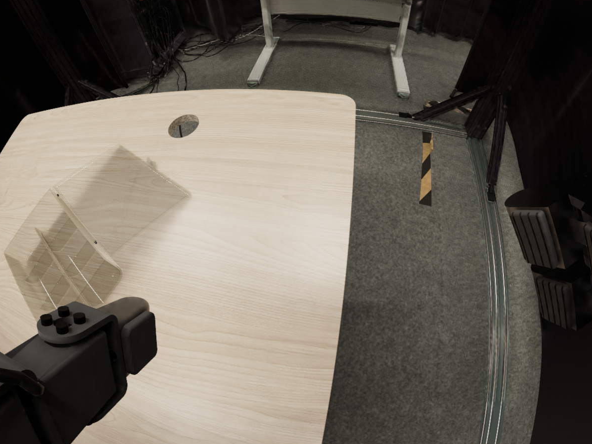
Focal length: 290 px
The surface at <400, 213> — depth?
Answer: 102 centimetres.
The clear plastic compartment organizer at <119, 199> or the surface at <86, 357>, farther from camera?
Answer: The clear plastic compartment organizer at <119, 199>.
What is the depth value of the surface at <115, 362>?
Answer: 8 centimetres.
Given the surface at <251, 441> and the surface at <404, 59>, return the one closer to the camera.
Answer: The surface at <251, 441>.
